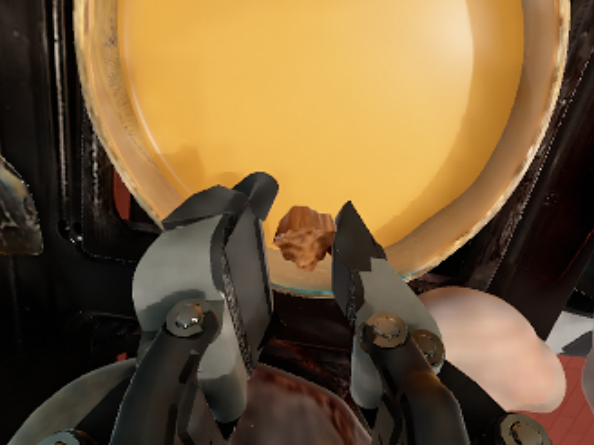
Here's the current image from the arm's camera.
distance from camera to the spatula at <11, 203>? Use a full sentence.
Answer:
The range from the camera to the spatula at <11, 203> is 0.271 m.
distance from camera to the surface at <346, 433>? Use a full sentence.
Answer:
The range from the camera to the surface at <346, 433> is 0.265 m.
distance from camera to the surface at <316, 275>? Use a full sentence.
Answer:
The range from the camera to the surface at <316, 275> is 0.193 m.
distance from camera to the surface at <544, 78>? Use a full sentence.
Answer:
The range from the camera to the surface at <544, 78> is 0.154 m.
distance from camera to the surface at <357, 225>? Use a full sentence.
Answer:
The range from the camera to the surface at <357, 225> is 0.116 m.
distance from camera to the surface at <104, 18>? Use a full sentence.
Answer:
The range from the camera to the surface at <104, 18> is 0.164 m.
